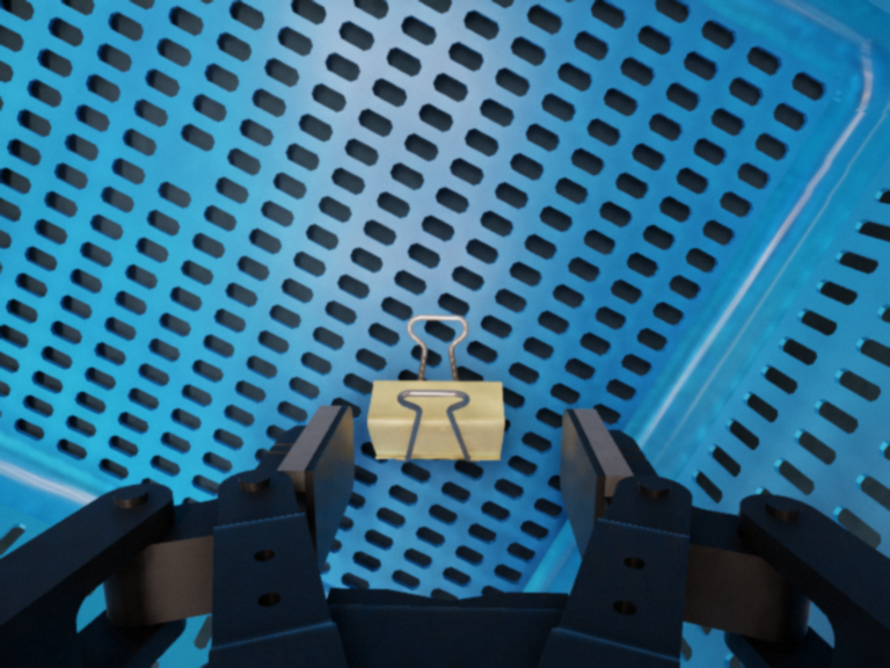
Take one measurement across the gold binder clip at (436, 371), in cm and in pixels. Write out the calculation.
Actual size ≈ 3.8 cm
Endpoints: (435, 459), (437, 314)
Size in pixels = √((437 − 435)² + (459 − 314)²) = 145 px
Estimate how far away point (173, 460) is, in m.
0.172
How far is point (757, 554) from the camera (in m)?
0.098
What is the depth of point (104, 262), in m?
0.164
